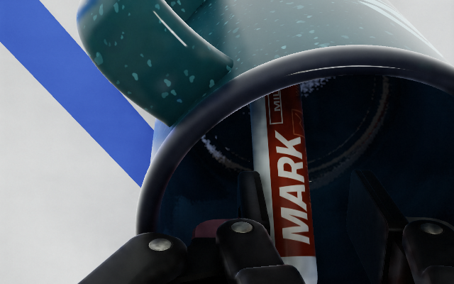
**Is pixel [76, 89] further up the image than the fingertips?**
Yes.

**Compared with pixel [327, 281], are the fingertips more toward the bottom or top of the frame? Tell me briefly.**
The fingertips are closer to the top edge than pixel [327, 281].

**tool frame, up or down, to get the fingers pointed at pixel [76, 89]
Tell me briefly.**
It's up in the gripper's frame.

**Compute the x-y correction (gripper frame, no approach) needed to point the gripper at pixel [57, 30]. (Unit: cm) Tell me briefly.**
Move 8.5 cm to the left and 4.5 cm up.

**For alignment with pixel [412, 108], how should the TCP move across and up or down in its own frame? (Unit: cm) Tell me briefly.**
Move 4.5 cm to the right and 1.9 cm up.

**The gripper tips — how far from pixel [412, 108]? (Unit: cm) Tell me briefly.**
It's 6.0 cm.

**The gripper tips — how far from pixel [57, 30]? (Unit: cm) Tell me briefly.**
It's 10.8 cm.

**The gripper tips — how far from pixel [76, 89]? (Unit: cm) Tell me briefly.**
It's 10.0 cm.

